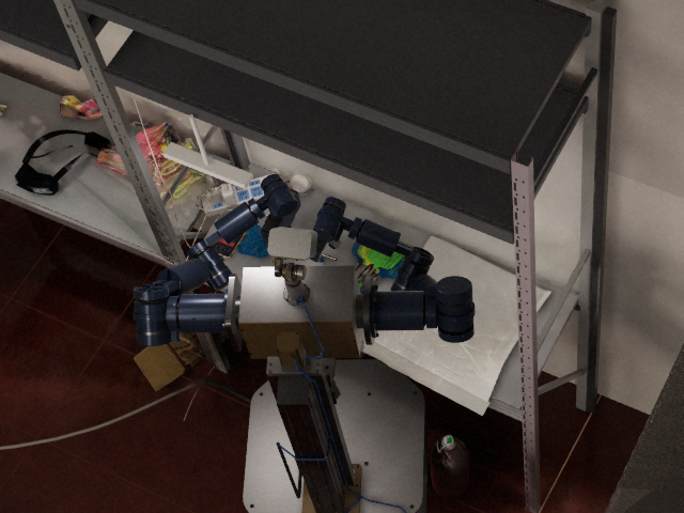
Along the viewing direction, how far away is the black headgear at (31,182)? 485 cm
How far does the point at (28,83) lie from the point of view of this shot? 509 cm
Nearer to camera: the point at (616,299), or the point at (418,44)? The point at (418,44)
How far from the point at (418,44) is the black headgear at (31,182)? 187 cm
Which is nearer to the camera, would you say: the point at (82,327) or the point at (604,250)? The point at (604,250)
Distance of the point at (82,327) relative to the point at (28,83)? 90 cm
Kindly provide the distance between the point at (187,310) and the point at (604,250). 113 cm
